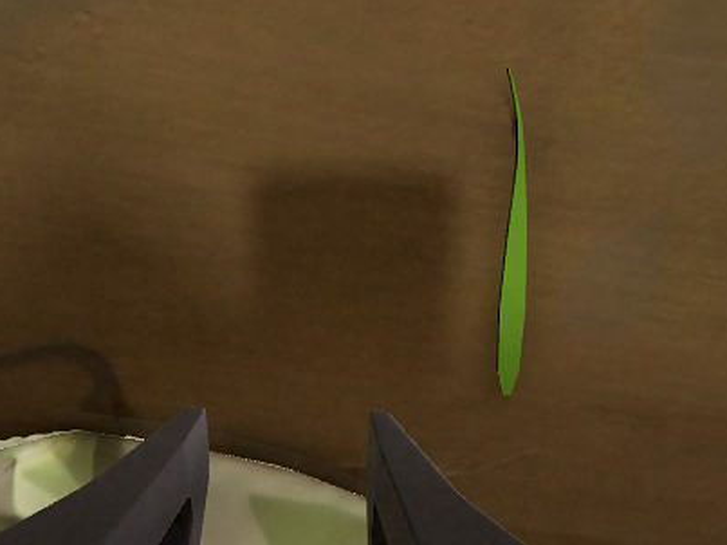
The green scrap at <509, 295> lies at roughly 164 millimetres from the camera.
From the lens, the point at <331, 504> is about 176 millimetres away.
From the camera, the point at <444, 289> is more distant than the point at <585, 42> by 24 millimetres.
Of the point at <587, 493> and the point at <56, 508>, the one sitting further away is the point at <587, 493>.
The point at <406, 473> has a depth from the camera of 83 millimetres.
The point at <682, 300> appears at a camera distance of 170 millimetres.
